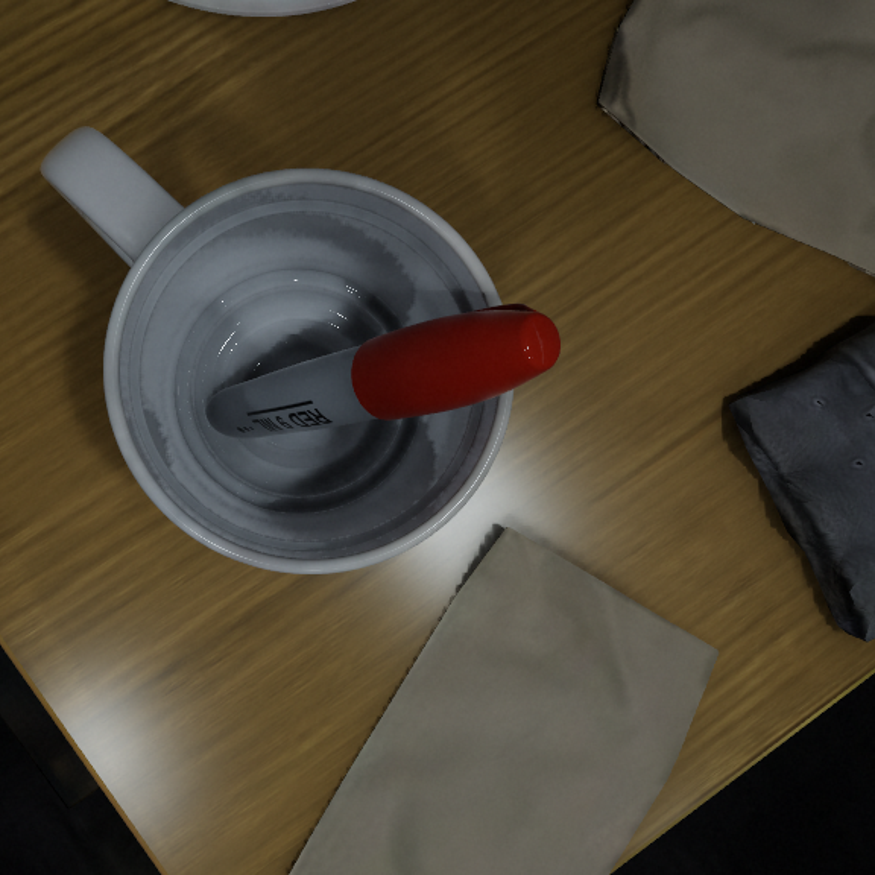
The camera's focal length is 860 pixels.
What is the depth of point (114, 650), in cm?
29.1
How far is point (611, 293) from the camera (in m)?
0.313
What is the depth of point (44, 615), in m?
0.288
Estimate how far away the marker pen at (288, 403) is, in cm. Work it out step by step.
True size ≈ 1.9 cm
Endpoints: (280, 369), (295, 432)
Apparent size = √((295 - 280)² + (432 - 369)²) = 65 px
Depth = focal length × true size / apparent size = 860 × 1.9 / 65 = 25.1 cm
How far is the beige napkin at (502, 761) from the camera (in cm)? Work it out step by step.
True size ≈ 10.2 cm
Endpoints: (393, 696), (630, 838)
Apparent size = √((630 - 393)² + (838 - 696)²) = 276 px
Depth = focal length × true size / apparent size = 860 × 10.2 / 276 = 31.8 cm
